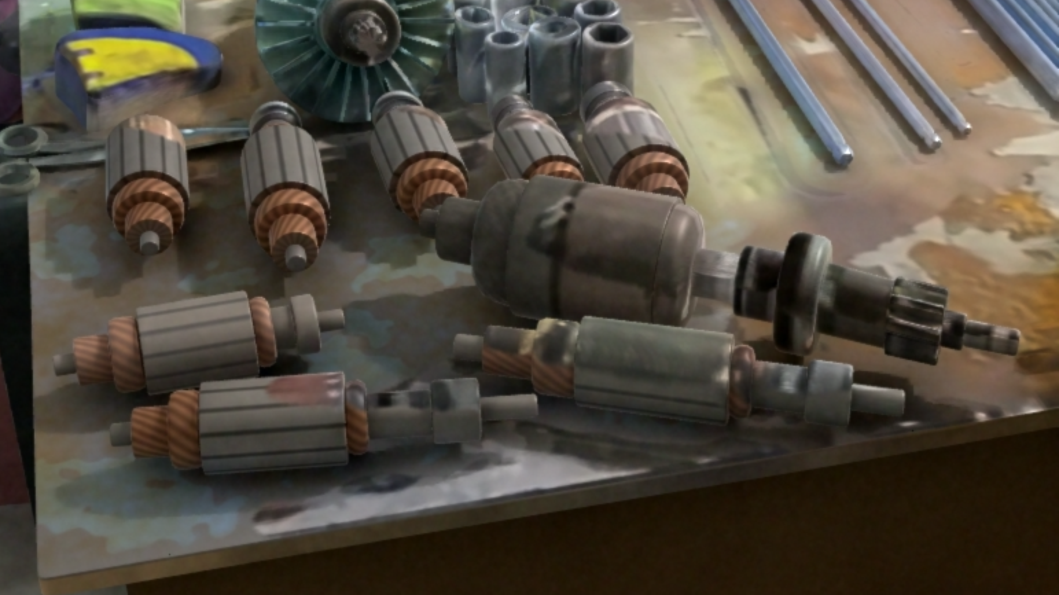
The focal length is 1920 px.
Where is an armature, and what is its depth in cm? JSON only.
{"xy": [584, 272], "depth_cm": 64.4}
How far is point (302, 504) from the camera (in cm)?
60.8
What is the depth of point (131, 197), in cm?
71.8
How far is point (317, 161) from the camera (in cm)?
73.4
